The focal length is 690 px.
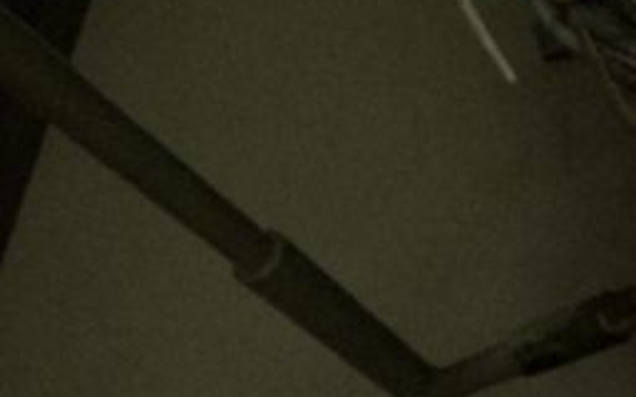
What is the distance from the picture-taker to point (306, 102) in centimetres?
141.6

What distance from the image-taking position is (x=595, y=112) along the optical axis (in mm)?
1077

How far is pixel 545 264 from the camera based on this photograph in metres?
1.008

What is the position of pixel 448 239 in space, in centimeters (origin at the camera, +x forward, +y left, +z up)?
(111.4, -21.8, -6.7)

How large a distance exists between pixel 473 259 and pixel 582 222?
0.180 metres

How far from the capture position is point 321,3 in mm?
1528

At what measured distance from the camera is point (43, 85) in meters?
0.171

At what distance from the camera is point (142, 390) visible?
51.09 inches

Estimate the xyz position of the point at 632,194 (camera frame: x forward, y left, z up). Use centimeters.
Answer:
(98.4, -47.6, 0.7)

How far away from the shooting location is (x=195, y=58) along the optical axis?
1657 mm

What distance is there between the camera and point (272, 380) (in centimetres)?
116.7

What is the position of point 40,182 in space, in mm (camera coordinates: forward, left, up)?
(1727, 614, 34)

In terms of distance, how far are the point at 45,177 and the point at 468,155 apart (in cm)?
103.1

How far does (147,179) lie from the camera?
190 millimetres
